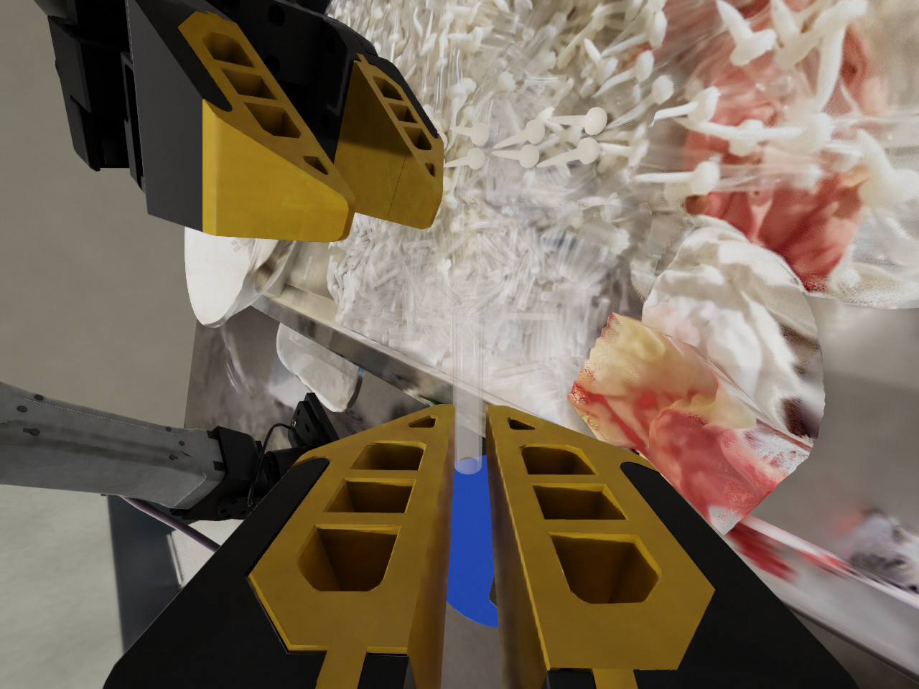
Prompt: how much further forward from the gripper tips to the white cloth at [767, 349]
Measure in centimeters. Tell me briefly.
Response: That'd be 7.6 cm.

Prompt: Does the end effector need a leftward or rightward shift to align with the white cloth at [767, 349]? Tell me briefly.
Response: Looks like right.

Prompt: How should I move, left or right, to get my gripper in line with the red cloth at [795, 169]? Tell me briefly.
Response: Looks like right.

